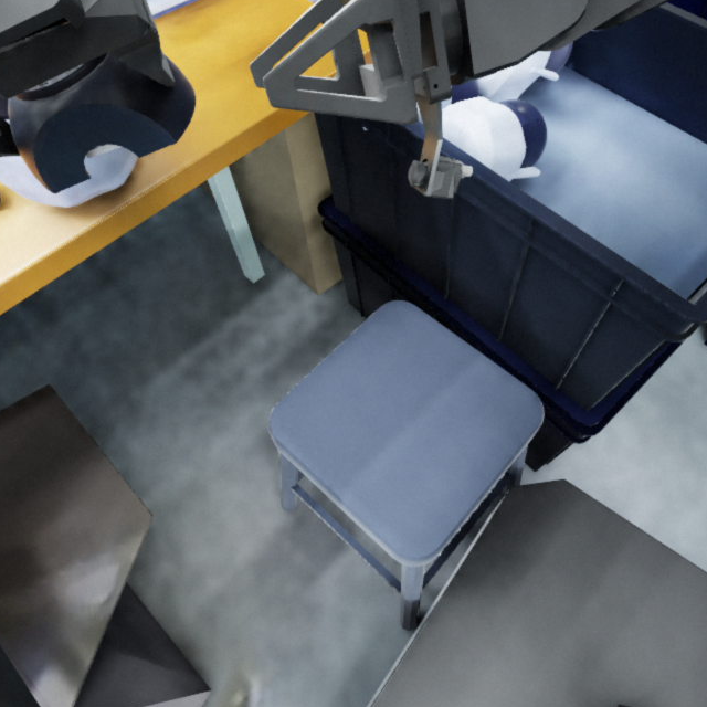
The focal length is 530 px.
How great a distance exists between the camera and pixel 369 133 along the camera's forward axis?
0.77 metres

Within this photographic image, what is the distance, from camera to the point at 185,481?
1.13m

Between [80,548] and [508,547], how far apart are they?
58.2 cm

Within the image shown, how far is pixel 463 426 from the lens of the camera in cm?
67.6

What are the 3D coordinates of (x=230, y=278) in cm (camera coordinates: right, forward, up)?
(-31.1, 138.2, 19.0)

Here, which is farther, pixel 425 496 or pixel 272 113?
pixel 425 496

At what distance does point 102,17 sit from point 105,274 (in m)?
1.32

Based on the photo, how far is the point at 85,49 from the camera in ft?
0.72

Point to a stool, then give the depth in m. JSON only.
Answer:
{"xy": [413, 466], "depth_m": 0.655}

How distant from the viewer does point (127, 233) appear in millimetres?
1475

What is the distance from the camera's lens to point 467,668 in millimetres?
728

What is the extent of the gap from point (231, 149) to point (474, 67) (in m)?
0.29

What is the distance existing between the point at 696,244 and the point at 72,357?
1284mm

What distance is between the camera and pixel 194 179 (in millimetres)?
518

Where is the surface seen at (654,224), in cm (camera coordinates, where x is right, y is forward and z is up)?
(42.7, 73.9, 18.2)

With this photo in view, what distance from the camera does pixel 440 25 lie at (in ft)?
0.94

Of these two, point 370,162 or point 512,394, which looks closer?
point 512,394

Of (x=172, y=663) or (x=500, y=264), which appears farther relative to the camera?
(x=172, y=663)
